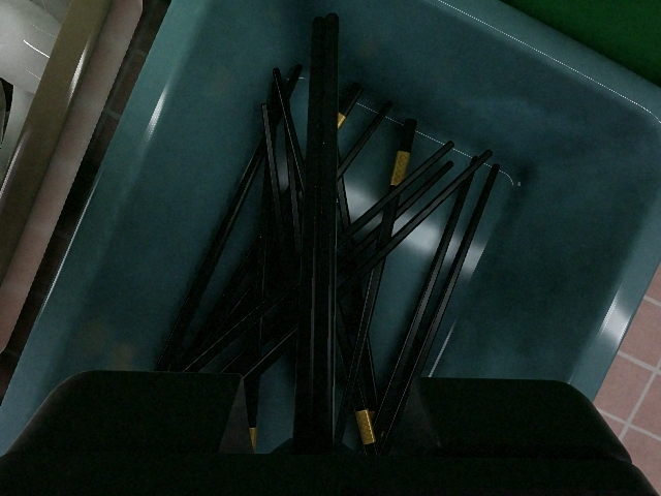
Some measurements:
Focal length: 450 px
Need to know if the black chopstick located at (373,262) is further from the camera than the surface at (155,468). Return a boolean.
True

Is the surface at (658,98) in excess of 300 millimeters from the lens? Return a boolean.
False

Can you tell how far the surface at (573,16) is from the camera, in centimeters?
Approx. 17.6 centimeters

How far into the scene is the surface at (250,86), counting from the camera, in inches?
Approx. 9.2 inches

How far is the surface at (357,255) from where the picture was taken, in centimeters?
Approx. 26.3 centimeters

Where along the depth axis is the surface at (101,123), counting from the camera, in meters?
Approx. 0.267 meters

